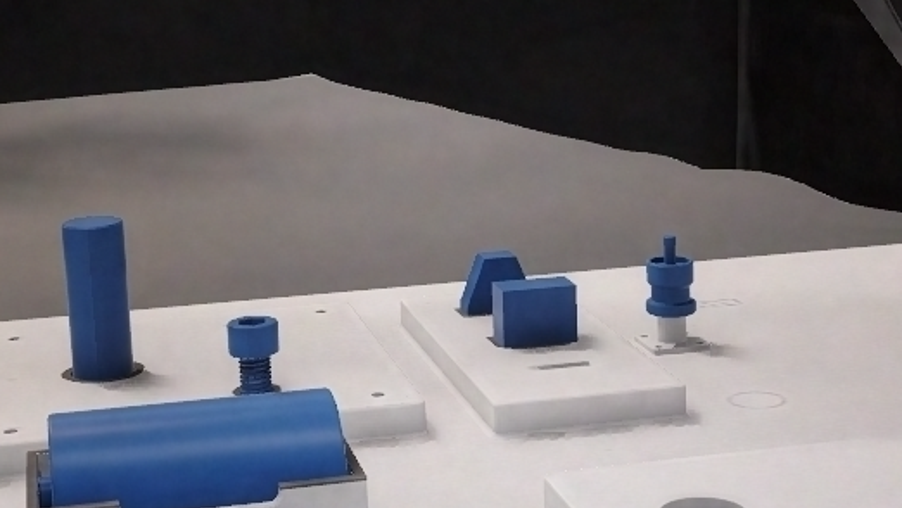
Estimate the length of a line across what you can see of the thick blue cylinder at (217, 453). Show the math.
Real size ≈ 5.7 cm
Endpoints: (50, 469), (343, 441)
Size in pixels = √((343 - 50)² + (469 - 441)²) = 294 px
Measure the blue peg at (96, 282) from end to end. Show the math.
Real size ≈ 4.3 cm
Endpoints: (91, 216), (104, 379)
Size in pixels = √((104 - 91)² + (379 - 216)²) = 164 px
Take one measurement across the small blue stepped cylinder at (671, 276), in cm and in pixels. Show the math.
Real size ≈ 2.4 cm
Endpoints: (671, 234), (671, 317)
Size in pixels = 317 - 234 = 83 px
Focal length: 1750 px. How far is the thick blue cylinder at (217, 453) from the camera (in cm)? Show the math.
Distance = focal length × real size / size in pixels = 1750 × 5.7 / 294 = 33.9 cm
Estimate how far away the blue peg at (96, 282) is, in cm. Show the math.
Distance = focal length × real size / size in pixels = 1750 × 4.3 / 164 = 45.9 cm
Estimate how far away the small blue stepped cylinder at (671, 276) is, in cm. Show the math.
Distance = focal length × real size / size in pixels = 1750 × 2.4 / 83 = 50.6 cm
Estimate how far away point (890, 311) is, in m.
0.537
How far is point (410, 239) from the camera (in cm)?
70.3
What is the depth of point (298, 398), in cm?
35.7
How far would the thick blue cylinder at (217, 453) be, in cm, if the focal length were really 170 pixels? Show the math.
Distance = focal length × real size / size in pixels = 170 × 5.7 / 294 = 3.3 cm
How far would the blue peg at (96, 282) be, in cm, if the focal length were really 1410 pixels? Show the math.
Distance = focal length × real size / size in pixels = 1410 × 4.3 / 164 = 37.0 cm
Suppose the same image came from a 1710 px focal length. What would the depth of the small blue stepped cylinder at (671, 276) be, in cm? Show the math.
Distance = focal length × real size / size in pixels = 1710 × 2.4 / 83 = 49.4 cm
